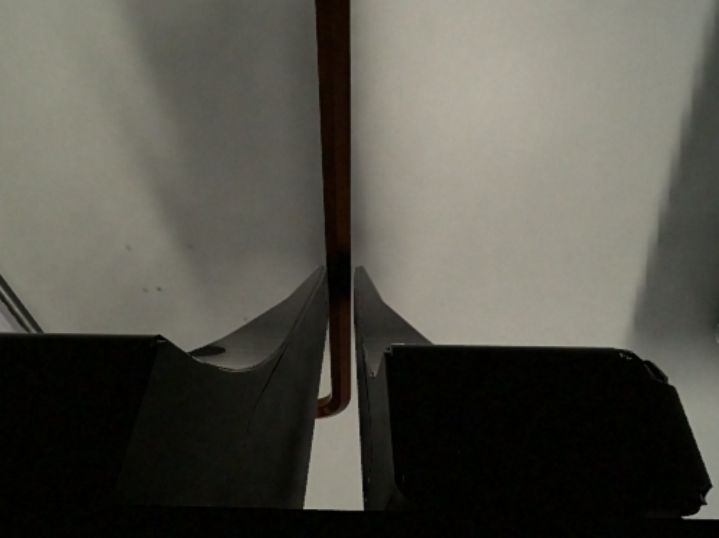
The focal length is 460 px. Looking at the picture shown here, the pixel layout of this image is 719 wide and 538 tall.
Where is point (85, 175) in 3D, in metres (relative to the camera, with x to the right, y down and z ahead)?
(-0.102, -0.035, 0.168)

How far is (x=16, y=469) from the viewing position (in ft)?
0.092

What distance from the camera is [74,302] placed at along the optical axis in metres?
0.205

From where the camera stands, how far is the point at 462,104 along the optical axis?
0.152m

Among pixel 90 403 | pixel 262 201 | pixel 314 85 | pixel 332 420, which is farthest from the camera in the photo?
pixel 332 420

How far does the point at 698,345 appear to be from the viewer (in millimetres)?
215

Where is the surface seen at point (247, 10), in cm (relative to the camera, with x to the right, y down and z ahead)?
(-3.3, -7.7, 13.7)

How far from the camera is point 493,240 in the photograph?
183 mm

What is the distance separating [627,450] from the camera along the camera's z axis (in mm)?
28

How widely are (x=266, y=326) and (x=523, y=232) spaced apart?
0.125 metres

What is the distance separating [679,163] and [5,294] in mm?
278

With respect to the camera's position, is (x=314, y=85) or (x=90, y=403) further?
(x=314, y=85)

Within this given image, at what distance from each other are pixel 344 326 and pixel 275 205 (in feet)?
0.183

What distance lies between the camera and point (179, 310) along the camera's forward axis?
0.679 ft

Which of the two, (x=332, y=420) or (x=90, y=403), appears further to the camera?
(x=332, y=420)

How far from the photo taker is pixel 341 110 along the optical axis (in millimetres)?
113

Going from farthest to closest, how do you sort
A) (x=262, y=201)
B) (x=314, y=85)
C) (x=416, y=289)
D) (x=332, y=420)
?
(x=332, y=420) → (x=416, y=289) → (x=262, y=201) → (x=314, y=85)

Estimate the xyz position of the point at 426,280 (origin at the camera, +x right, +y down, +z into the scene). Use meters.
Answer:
(0.028, 0.005, 0.195)

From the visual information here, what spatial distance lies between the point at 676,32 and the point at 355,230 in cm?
11.7

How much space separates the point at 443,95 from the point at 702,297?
14.5 centimetres

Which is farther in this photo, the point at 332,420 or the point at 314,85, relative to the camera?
the point at 332,420

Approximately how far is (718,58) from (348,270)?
13.0 centimetres

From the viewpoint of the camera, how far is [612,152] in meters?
0.161
